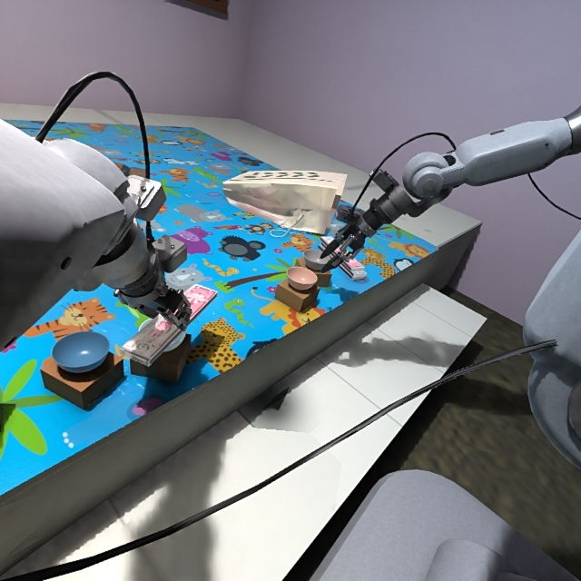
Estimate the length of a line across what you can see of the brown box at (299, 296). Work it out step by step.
Actual span ≈ 10.8 cm
Edge pixels: (275, 290), (315, 300)
Span in pixels = √((315 − 275)² + (300 − 290)²) = 41 px
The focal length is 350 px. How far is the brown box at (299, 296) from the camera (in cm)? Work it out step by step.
Distance = focal length × actual span / span in pixels = 350 × 10.8 / 41 = 92.2 cm
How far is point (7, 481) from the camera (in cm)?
44.4
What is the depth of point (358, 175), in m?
2.219
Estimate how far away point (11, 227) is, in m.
0.106
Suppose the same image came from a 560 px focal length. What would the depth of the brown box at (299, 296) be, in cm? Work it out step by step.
Distance = focal length × actual span / span in pixels = 560 × 10.8 / 41 = 147.5 cm
